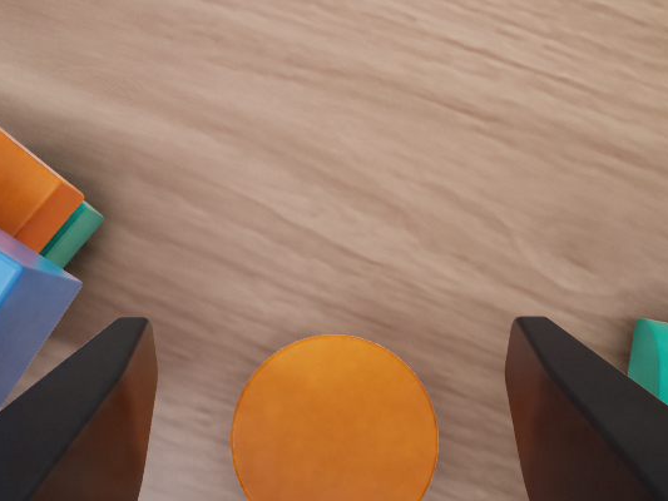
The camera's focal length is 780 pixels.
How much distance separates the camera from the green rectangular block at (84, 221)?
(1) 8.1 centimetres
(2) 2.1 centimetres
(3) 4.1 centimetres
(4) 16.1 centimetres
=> 4
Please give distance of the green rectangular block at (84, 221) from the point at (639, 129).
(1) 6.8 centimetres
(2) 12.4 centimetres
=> 2
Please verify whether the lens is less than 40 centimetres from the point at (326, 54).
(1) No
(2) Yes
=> 2
